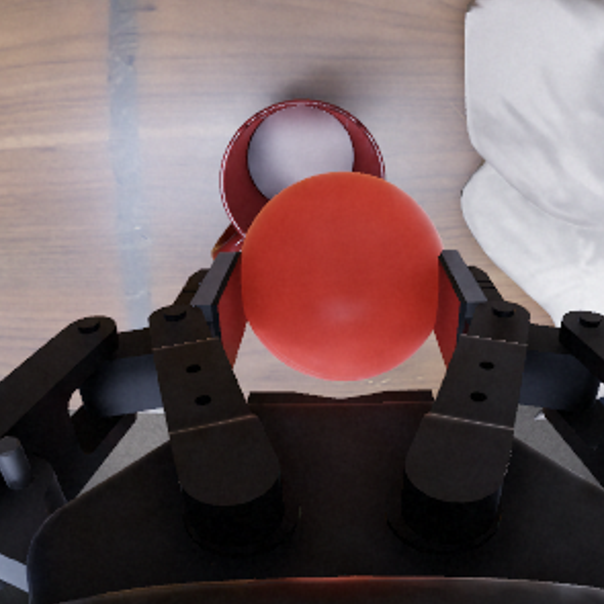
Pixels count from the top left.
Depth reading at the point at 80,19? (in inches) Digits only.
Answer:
11.7
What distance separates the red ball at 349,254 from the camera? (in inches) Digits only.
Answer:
5.1
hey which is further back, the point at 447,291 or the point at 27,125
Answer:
point at 27,125
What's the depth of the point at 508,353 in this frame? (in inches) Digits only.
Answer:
3.3
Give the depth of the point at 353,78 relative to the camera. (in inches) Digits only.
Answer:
12.6
